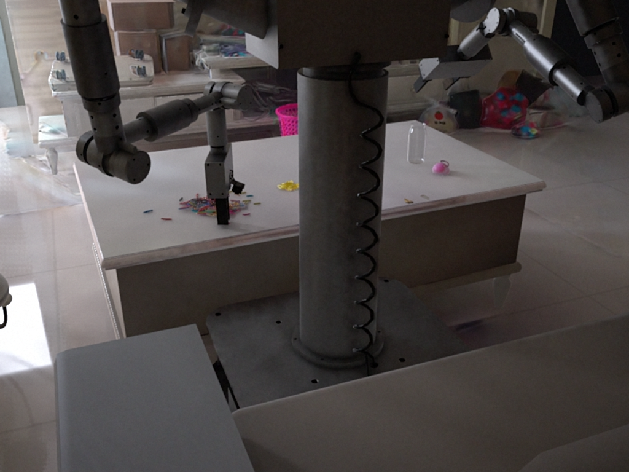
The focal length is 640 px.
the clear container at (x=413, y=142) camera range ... 190 cm
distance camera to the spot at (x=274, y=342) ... 133 cm
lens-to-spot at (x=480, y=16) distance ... 113 cm
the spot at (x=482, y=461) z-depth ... 83 cm
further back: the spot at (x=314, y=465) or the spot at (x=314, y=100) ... The spot at (x=314, y=100)
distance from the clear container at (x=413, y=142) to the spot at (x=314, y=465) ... 125 cm
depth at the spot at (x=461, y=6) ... 115 cm
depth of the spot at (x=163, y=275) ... 148 cm
